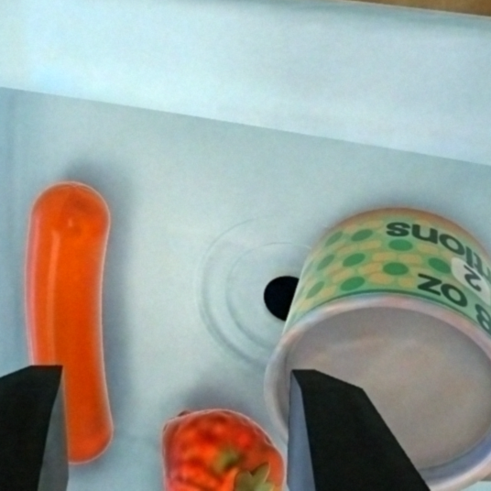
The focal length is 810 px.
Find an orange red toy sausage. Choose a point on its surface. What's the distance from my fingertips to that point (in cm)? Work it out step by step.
Where the fingertips would meet: at (180, 413), depth ≈ 15.2 cm
Orange red toy sausage: at (77, 233), depth ≈ 25.4 cm
Forward = object depth - fingertip depth = 25.4 - 15.2 = 10.2 cm
Right of the fingertips ≈ -3.3 cm
Down from the fingertips ≈ -3.3 cm
Straight-line distance = √(forward² + right² + down²) = √(10.2² + (-3.3)² + (-3.3)²) = 11.2 cm
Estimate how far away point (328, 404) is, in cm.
13.8
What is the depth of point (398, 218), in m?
0.239
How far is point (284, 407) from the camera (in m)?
0.224
